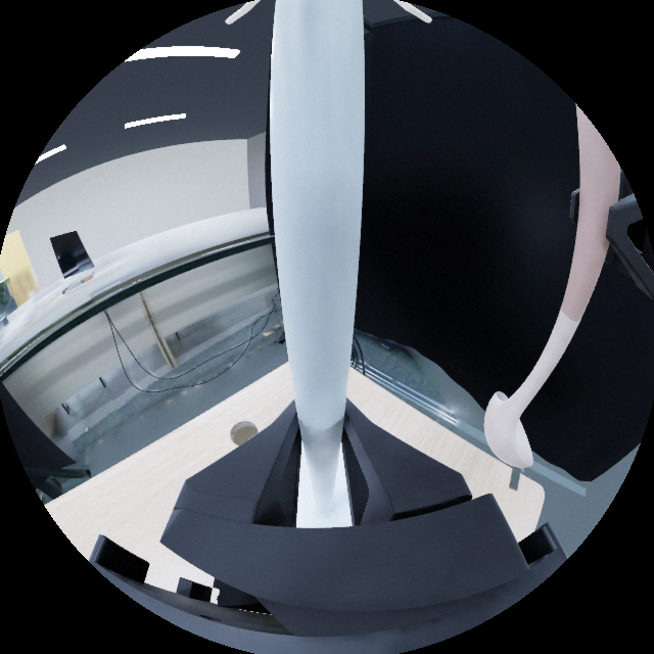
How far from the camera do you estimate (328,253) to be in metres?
0.04

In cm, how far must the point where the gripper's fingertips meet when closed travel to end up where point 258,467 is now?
6.6

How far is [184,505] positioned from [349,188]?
0.230ft

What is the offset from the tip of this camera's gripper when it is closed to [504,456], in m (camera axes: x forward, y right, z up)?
(0.025, 0.158, -0.072)

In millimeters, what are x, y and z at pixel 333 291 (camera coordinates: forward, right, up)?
(49, 1, 8)

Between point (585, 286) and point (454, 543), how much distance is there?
125mm

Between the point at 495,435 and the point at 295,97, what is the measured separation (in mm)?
235

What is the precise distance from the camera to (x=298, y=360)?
2.43 inches

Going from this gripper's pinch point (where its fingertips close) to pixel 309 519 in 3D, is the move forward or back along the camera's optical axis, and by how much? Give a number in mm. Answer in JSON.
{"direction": "forward", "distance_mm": 100}

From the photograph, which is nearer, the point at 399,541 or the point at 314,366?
the point at 399,541

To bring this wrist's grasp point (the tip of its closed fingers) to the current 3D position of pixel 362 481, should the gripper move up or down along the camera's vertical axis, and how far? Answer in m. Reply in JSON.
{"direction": "down", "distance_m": 0.024}

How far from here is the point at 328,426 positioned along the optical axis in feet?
0.27

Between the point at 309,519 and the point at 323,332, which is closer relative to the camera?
the point at 323,332

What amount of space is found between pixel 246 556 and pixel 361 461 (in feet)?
0.14

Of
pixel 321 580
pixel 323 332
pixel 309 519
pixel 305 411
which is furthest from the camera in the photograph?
pixel 309 519

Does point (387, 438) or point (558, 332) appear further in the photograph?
point (558, 332)

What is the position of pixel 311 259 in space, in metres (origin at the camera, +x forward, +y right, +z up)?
(0.044, -0.003, 0.013)

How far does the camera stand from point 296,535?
29 millimetres

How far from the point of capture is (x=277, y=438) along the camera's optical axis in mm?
63

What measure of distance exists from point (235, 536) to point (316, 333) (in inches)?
1.88

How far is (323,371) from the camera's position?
62 mm

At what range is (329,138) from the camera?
0.099 ft

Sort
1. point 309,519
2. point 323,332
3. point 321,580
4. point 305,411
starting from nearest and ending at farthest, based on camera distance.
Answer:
point 321,580
point 323,332
point 305,411
point 309,519

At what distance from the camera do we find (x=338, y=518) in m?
0.21

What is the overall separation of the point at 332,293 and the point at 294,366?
27 mm

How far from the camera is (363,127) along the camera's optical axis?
33mm

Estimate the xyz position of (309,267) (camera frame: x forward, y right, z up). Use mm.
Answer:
(45, -4, 12)
